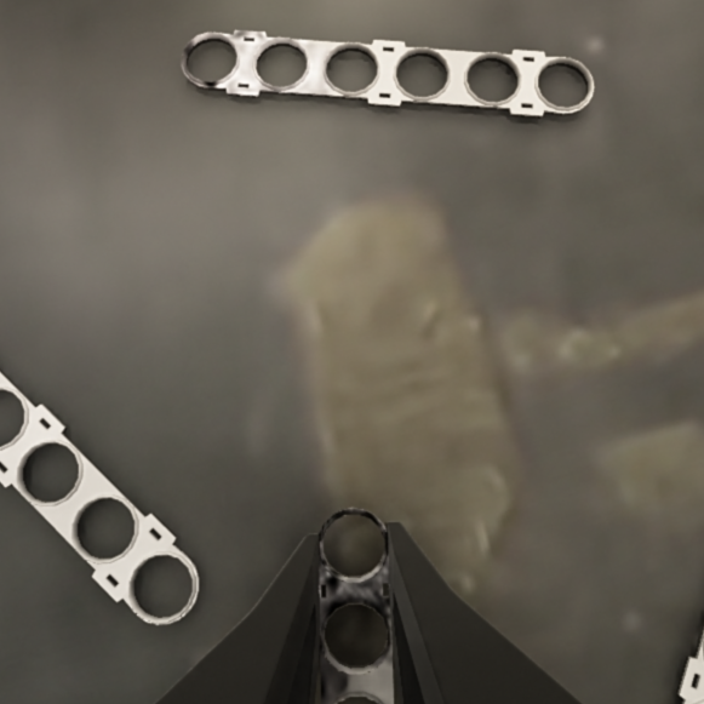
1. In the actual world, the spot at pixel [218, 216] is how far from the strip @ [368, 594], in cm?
around 10.4 centimeters
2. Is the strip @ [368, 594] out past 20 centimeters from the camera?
nope
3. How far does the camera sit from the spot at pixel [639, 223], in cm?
around 12.0 centimeters
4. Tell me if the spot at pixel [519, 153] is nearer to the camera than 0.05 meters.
nope
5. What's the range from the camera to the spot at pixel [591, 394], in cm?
around 11.4 centimeters
